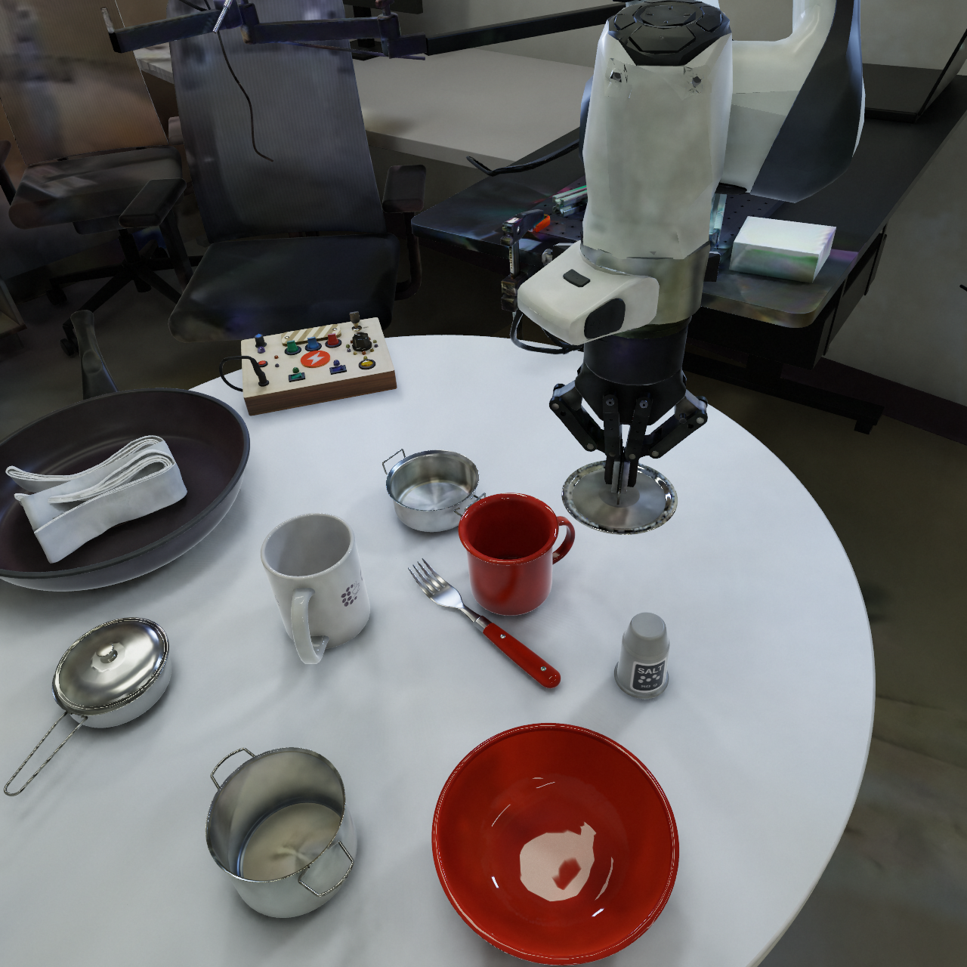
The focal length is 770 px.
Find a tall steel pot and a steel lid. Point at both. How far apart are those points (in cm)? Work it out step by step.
Tall steel pot: at (253, 817), depth ≈ 58.8 cm
Steel lid: at (600, 508), depth ≈ 66.4 cm
Offset in the image plane ≈ 36.0 cm
Depth offset = 66.4 - 58.8 = 7.6 cm
Straight-line distance = √(offset in the image plane² + depth offset²) = √(36.0² + 7.6²) = 36.8 cm
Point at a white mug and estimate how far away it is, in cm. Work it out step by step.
Pixel: (338, 604)
Edges: (296, 516), (342, 644)
Size in the image = √((342 - 296)² + (644 - 516)²) = 136 px
Actual size ≈ 12.4 cm
Depth = focal length × actual size / size in the image = 770 × 12.4 / 136 = 70.2 cm
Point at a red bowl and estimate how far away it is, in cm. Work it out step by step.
Pixel: (585, 878)
Edges: (431, 844), (679, 844)
Size in the image = 679 - 431 = 248 px
Actual size ≈ 16.3 cm
Depth = focal length × actual size / size in the image = 770 × 16.3 / 248 = 50.6 cm
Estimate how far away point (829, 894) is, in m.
1.215
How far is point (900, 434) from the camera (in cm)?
206.3
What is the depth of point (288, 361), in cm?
104.2
